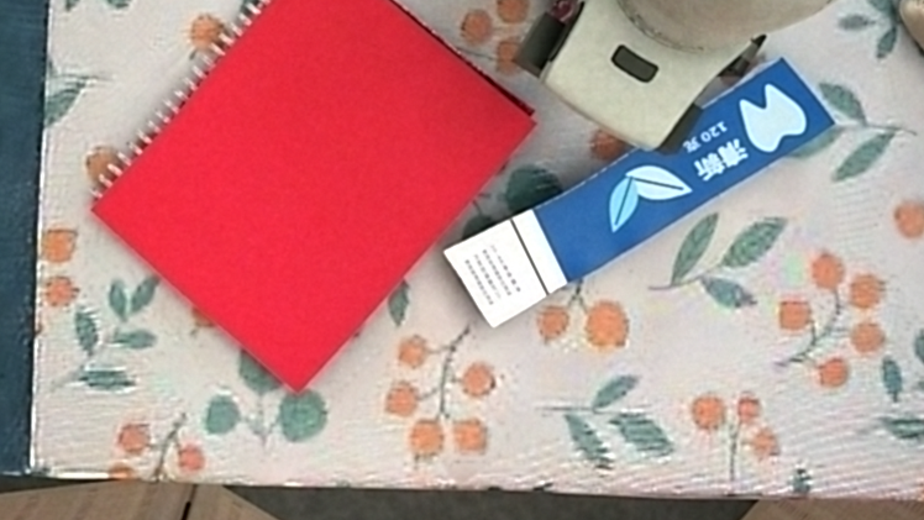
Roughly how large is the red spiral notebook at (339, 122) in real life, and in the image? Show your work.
Real size ≈ 21.3 cm
Opposite edges: (187, 299), (424, 24)
Apparent size = √((424 - 187)² + (299 - 24)²) = 363 px
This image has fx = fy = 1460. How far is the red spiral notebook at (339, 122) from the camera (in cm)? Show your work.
Depth = focal length · real size / apparent size = 1460 · 21.3 / 363 = 85.7 cm
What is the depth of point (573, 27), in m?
0.670
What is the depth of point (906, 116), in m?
0.880
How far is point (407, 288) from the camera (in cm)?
87.6
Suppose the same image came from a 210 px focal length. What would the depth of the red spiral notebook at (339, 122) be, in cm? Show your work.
Depth = focal length · real size / apparent size = 210 · 21.3 / 363 = 12.3 cm
